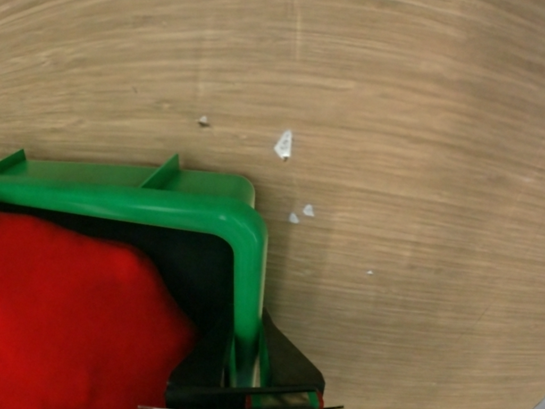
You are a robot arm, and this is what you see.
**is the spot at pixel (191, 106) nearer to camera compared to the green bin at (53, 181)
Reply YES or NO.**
NO

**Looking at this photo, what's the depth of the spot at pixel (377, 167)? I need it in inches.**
6.8 inches

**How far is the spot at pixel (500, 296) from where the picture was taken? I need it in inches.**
7.6 inches

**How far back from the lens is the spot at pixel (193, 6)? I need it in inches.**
5.8 inches

